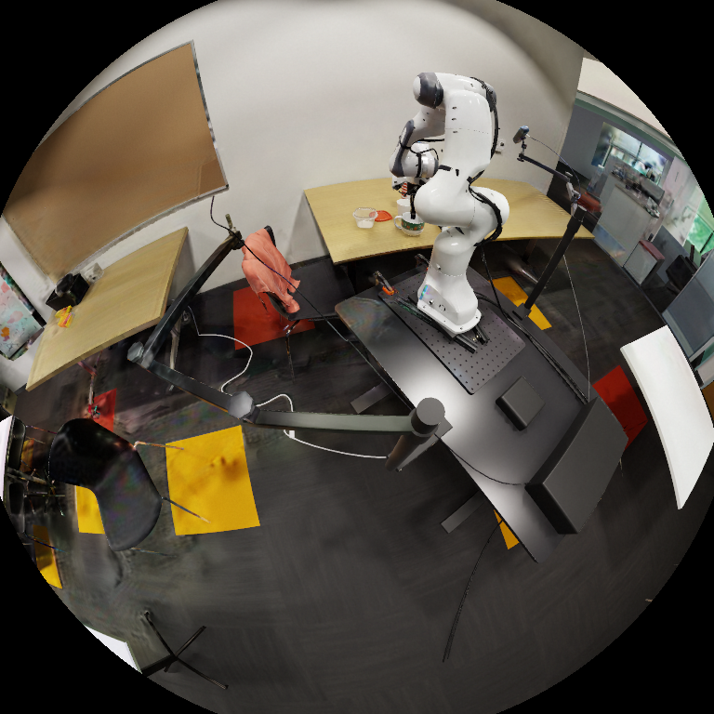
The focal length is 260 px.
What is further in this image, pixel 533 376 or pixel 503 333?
pixel 503 333

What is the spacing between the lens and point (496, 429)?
25.02 inches

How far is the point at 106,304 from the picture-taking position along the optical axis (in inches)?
41.91

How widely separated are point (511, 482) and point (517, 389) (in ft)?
0.85

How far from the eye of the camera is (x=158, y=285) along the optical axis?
3.559ft

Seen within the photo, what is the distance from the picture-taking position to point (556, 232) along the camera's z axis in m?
1.31

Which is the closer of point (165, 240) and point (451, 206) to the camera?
point (451, 206)

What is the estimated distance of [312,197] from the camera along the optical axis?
1456mm

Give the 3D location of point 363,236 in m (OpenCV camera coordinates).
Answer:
(0.034, -0.583, 1.188)

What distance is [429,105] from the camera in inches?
16.13

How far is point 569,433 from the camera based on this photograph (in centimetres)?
57.0

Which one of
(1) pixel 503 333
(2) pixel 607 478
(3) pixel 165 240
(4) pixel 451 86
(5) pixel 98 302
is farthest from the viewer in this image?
(3) pixel 165 240

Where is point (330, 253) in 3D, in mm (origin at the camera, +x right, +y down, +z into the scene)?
(-119, -467, 1123)

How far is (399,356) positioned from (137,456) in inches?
49.54

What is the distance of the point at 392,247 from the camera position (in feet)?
3.73

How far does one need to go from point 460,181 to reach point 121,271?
79.00 inches

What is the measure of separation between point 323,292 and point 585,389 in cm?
127.8
